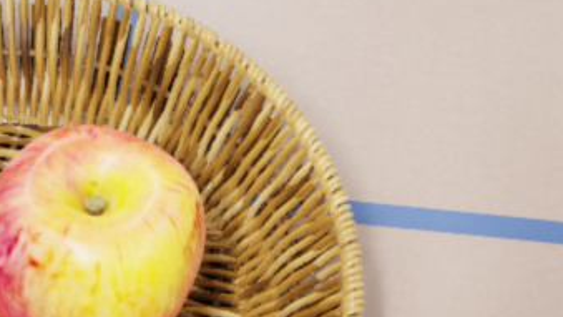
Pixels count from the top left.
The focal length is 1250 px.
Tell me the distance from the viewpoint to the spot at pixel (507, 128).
47.5 cm

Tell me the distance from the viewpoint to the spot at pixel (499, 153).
46.9 cm

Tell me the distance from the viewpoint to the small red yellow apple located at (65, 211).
36.2 cm

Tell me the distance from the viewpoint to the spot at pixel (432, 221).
45.2 cm

